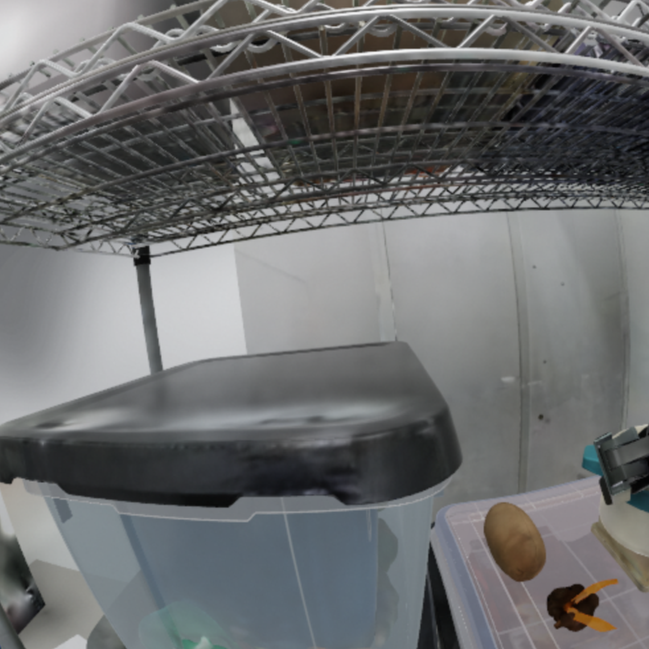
From the viewpoint of this shot, is the light brown oval toy at (509, 541) under 0.2 m away?
a: No
b: Yes
a
Measure how far the small plush bear at (578, 615) and the dark lid at (357, 439) are from each other.
a: 0.303 m
b: 0.160 m
a
Check which of the surface at (524, 1) and the small plush bear at (578, 615) is farther from the camera.
a: the surface at (524, 1)
b: the small plush bear at (578, 615)
b
camera distance: the surface at (138, 270) less than the surface at (44, 456)?
a: Yes
b: No
b
Does the camera see the surface at (620, 377) from a shorter distance than the dark lid at (357, 439)?
a: No
b: Yes
a
Say which is nearer to the lens: the surface at (448, 243) or the surface at (561, 602).
a: the surface at (561, 602)
b: the surface at (448, 243)
a
At what distance from the camera does the surface at (319, 417) appear?
a: 0.298 m
b: 0.180 m
c: 0.493 m
a
The surface at (448, 243) from the light brown oval toy at (509, 541), distance?
a: 1.648 m
b: 1.019 m
b
